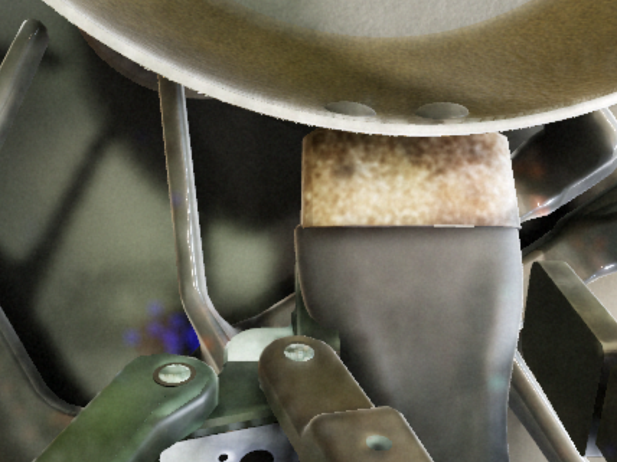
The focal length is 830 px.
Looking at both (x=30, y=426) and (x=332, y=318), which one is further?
(x=30, y=426)

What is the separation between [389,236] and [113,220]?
0.112 m

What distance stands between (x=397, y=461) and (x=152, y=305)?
146 millimetres

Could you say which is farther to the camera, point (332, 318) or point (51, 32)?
point (51, 32)

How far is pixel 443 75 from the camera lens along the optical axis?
172mm

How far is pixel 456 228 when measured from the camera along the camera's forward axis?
0.475 feet

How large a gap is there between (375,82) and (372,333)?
0.187 ft

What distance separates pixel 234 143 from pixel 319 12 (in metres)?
0.064

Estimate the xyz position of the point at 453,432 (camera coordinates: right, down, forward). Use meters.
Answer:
(0.023, 0.032, 0.131)

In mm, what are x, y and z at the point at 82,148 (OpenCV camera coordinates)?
(-64, -23, 232)

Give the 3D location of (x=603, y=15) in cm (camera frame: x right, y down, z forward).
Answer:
(6.2, -4.6, 17.7)

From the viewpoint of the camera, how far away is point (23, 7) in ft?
0.773

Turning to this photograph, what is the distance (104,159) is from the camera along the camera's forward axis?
0.763 feet

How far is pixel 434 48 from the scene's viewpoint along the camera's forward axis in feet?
0.592

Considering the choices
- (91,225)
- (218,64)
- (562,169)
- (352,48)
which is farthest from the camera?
(91,225)

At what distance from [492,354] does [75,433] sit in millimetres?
68

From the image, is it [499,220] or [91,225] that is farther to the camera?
[91,225]

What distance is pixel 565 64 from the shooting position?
0.549 feet

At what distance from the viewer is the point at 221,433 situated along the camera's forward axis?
117mm

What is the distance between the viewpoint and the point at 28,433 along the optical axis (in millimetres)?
198

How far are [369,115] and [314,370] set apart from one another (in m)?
0.052

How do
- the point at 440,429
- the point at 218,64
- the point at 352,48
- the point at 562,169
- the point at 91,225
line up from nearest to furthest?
the point at 440,429 < the point at 218,64 < the point at 352,48 < the point at 562,169 < the point at 91,225

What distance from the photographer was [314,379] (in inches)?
4.61
